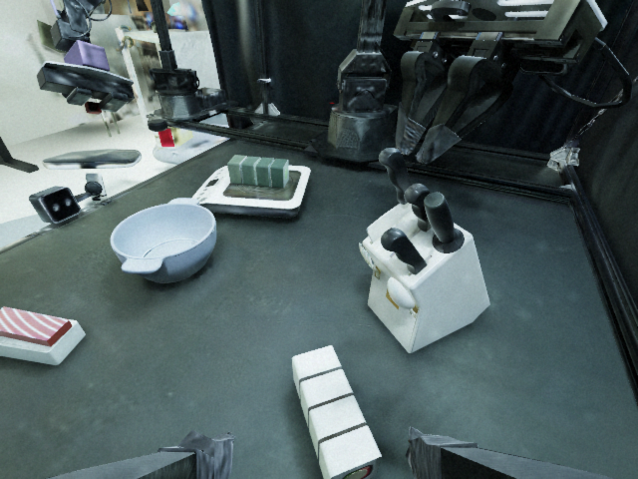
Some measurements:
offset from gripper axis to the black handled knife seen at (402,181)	68 mm to the right, 134 mm up
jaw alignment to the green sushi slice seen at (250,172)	110 mm to the left, 206 mm up
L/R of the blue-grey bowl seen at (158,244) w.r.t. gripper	left
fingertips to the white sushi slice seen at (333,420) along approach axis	110 mm
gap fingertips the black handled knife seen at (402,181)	201 mm
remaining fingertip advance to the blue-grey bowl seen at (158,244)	313 mm
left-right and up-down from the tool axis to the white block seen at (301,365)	15 mm to the left, 18 mm down
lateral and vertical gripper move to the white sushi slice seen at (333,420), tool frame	10 mm to the right, 46 mm down
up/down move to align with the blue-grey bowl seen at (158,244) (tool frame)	87 mm up
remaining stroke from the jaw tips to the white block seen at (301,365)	143 mm
